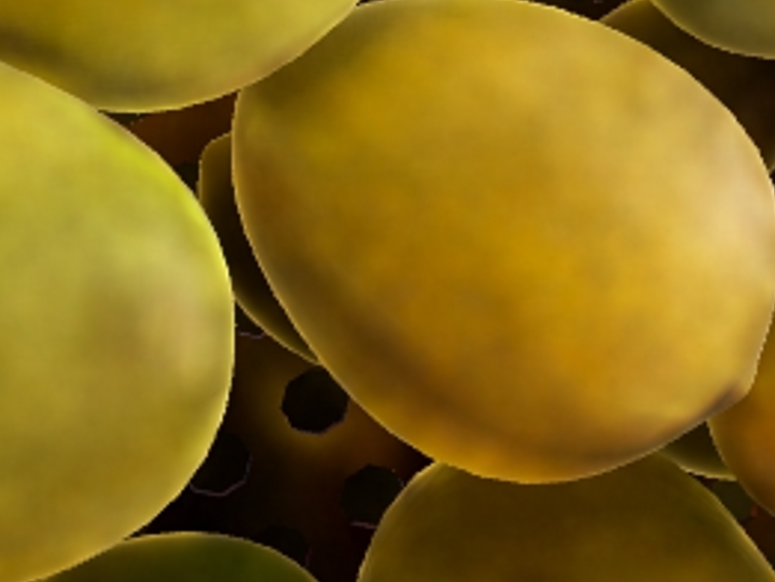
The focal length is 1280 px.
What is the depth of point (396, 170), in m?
0.13
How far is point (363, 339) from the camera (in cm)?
13.6
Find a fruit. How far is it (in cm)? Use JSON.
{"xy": [470, 170], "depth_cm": 12.6}
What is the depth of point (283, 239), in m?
0.14
